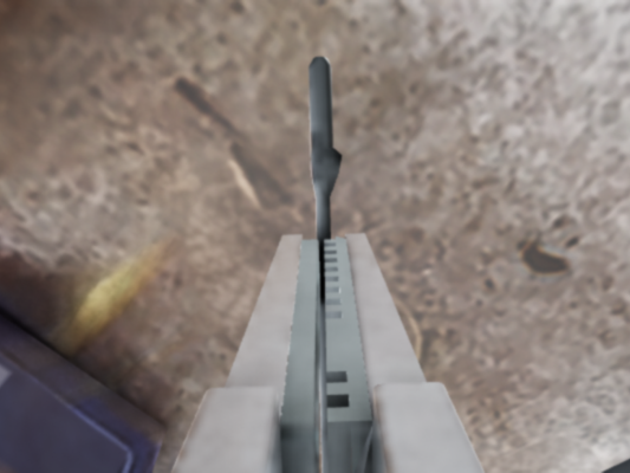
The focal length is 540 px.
Measured in 3D, the distance from the surface at 309,186 to the surface at 4,447 is 20.2 centimetres.
Relative to the camera, the surface at 111,78 is deeper than the surface at 383,289 by 19.4 centimetres.
Along the optical axis, the surface at 309,186 lies beyond the surface at 317,69 by 18.9 centimetres.
The surface at 317,69 and the surface at 383,289 are 4.4 centimetres apart.
